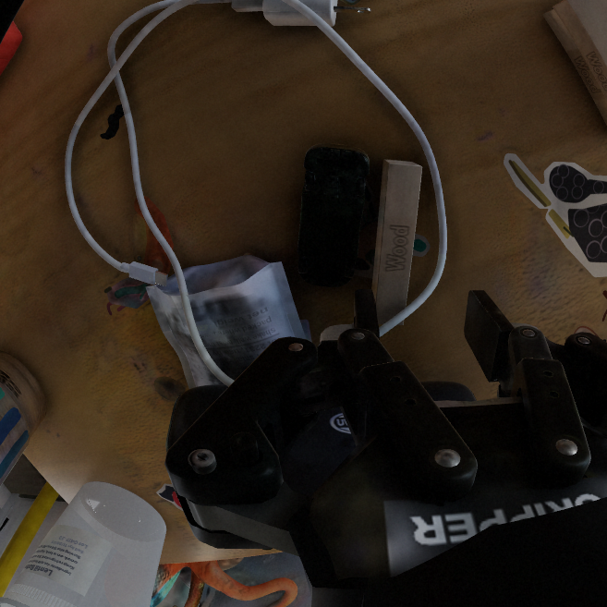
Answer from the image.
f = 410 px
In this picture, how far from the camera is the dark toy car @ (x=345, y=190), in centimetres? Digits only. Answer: 17.1
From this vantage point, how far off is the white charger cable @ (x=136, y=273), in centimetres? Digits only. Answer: 19.9
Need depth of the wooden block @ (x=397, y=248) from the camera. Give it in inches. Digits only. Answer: 6.9
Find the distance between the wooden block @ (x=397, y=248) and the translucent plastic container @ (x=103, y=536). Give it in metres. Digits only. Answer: 0.286
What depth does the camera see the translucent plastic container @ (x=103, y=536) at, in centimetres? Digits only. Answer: 25.1
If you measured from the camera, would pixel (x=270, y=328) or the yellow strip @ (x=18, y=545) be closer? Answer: pixel (x=270, y=328)
